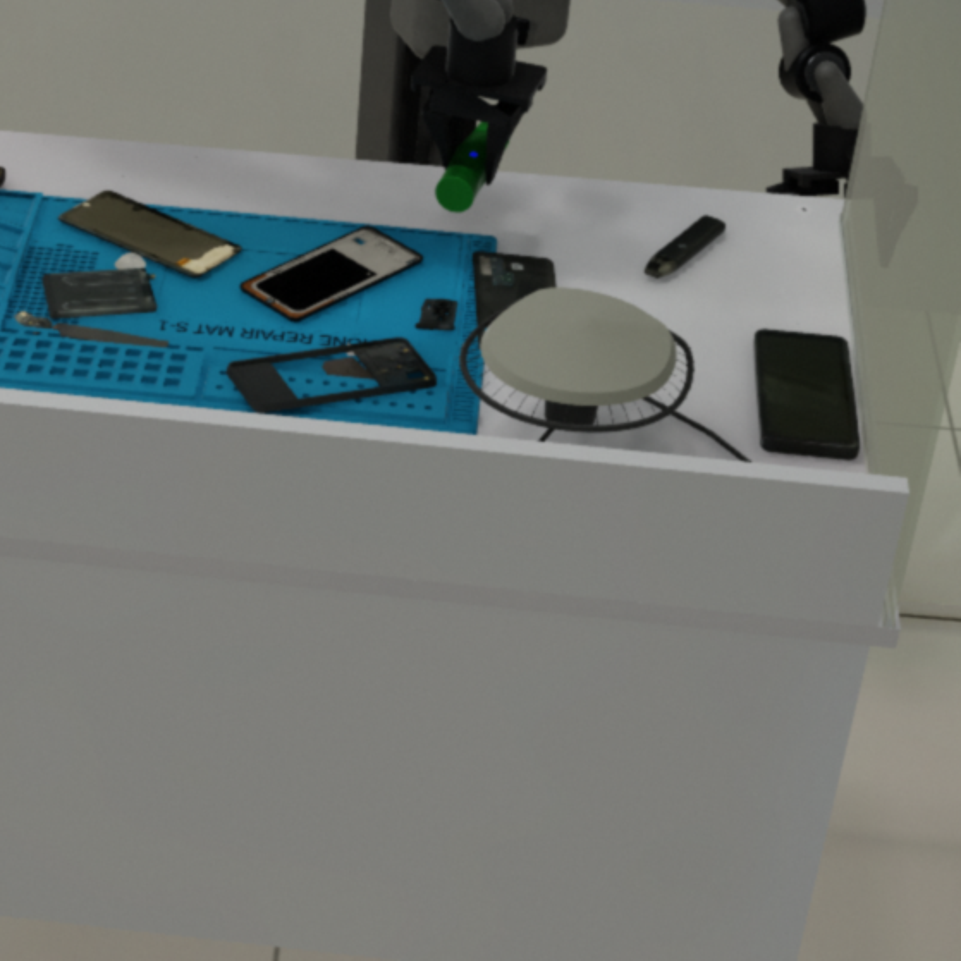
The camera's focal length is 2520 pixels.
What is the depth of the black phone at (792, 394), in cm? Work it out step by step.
Physical size ≈ 8.2 cm
Edge pixels: (756, 397), (854, 391)
Size in the image = √((854 − 756)² + (397 − 391)²) = 98 px
Distance = focal length × physical size / size in the image = 2520 × 8.2 / 98 = 210.9 cm
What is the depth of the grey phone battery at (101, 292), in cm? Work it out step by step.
Physical size ≈ 9.0 cm
Edge pixels: (44, 296), (152, 289)
Size in the image = √((152 − 44)² + (296 − 289)²) = 108 px
Distance = focal length × physical size / size in the image = 2520 × 9.0 / 108 = 210.0 cm
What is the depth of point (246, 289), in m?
2.114
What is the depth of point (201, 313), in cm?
209.1
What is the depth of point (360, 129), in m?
2.781
